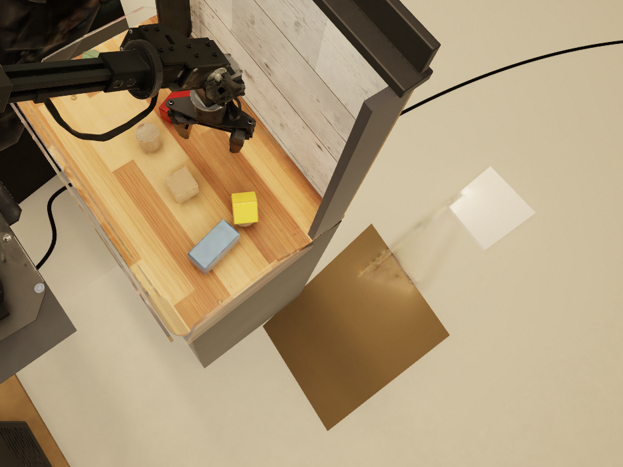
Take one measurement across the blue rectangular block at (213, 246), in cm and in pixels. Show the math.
True size ≈ 6.3 cm
Endpoints: (195, 265), (233, 227)
Apparent size = √((233 − 195)² + (265 − 227)²) = 54 px
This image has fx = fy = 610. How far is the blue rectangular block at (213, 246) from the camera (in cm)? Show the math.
Distance from the camera = focal length × true size ÷ apparent size = 610 × 6.3 ÷ 54 = 71.2 cm
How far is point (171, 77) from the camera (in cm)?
54.5
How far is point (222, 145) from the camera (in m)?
0.812
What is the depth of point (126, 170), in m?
0.783
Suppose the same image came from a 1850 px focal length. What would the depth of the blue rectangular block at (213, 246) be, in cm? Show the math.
Distance from the camera = focal length × true size ÷ apparent size = 1850 × 6.3 ÷ 54 = 215.8 cm
